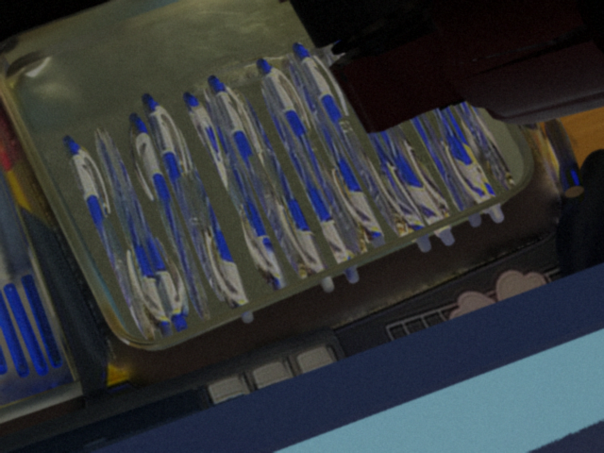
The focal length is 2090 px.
Which one is less deep in the scene, the spot at pixel (233, 46) or the spot at pixel (420, 415)? Answer in a sentence.
=> Between the spot at pixel (233, 46) and the spot at pixel (420, 415), the one that comes first in depth is the spot at pixel (420, 415).
distance the spot at pixel (122, 288) and the spot at pixel (373, 418)
Round it. Answer in a sentence.
=> The distance separating the spot at pixel (122, 288) and the spot at pixel (373, 418) is roughly 43 cm.
Is the spot at pixel (55, 170) farther from the camera than the spot at pixel (373, 418), or is it the other way around? Answer in a sentence.
=> In this photo, of the spot at pixel (55, 170) and the spot at pixel (373, 418), the more distant one is the spot at pixel (55, 170).
Need depth of the spot at pixel (454, 236) from the camera. Round it. Answer in a sentence.
=> The spot at pixel (454, 236) is at a depth of 113 cm.
how far the spot at pixel (454, 236) from the spot at pixel (55, 170)
Round it. Answer in a sentence.
=> The spot at pixel (454, 236) and the spot at pixel (55, 170) are 22 cm apart.
If you stretched a string from the spot at pixel (260, 99) straight to the spot at pixel (233, 46), how long would it be? Round it. Answer in a sentence.
=> The spot at pixel (233, 46) lies at a distance from the spot at pixel (260, 99) of about 4 cm.
